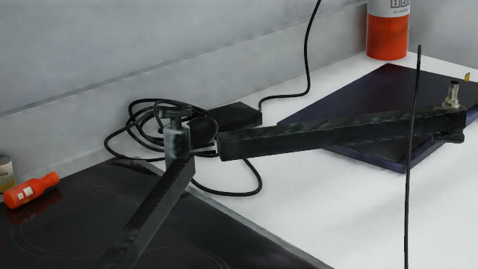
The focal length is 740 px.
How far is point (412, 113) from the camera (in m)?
0.781
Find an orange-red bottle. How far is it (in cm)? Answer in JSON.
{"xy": [29, 187], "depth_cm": 101.2}
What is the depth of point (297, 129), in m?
0.812
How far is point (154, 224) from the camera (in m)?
0.736
